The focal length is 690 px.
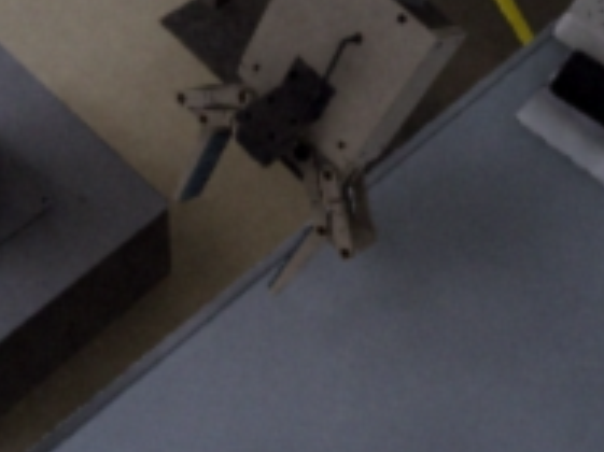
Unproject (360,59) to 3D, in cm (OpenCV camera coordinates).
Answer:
(2.8, -7.7, 33.7)

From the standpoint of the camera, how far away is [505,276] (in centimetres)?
55.2

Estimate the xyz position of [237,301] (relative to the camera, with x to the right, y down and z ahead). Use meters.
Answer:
(-0.047, 0.058, 0.506)

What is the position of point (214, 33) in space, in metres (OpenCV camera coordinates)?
(-0.188, -0.407, 1.547)

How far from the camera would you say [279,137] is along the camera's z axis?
344 mm

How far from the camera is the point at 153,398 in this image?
46.3cm

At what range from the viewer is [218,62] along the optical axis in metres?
1.512

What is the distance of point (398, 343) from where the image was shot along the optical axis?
510mm

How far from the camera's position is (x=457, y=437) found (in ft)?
1.585

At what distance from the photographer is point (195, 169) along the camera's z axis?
42.5cm

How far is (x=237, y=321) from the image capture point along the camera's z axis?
1.636 ft

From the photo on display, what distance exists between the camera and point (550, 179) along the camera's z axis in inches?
23.79
